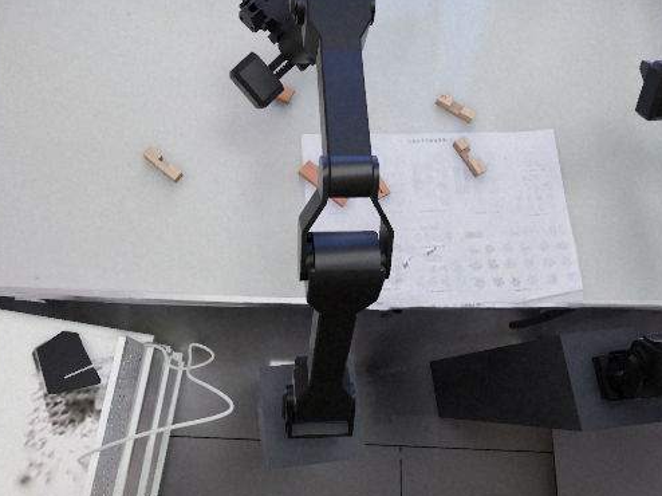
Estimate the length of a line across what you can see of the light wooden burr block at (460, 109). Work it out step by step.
True size: about 6.7 cm
Edges: (438, 97), (473, 117)
Apparent size = sqrt((473 - 438)^2 + (117 - 97)^2) = 40 px
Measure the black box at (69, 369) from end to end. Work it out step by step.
True size: about 10.6 cm
Edges: (60, 332), (75, 390)
Apparent size = sqrt((75 - 60)^2 + (390 - 332)^2) = 60 px
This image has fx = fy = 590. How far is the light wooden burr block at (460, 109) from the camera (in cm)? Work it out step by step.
Depth = focal length * true size / apparent size = 590 * 6.7 / 40 = 98.8 cm
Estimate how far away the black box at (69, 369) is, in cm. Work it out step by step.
Depth = focal length * true size / apparent size = 590 * 10.6 / 60 = 104.2 cm
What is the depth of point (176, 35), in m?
1.012
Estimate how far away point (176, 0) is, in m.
1.032
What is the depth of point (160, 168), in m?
0.923
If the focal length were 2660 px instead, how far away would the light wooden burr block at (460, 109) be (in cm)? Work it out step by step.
Depth = focal length * true size / apparent size = 2660 * 6.7 / 40 = 445.6 cm
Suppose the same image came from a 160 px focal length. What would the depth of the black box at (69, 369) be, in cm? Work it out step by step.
Depth = focal length * true size / apparent size = 160 * 10.6 / 60 = 28.3 cm
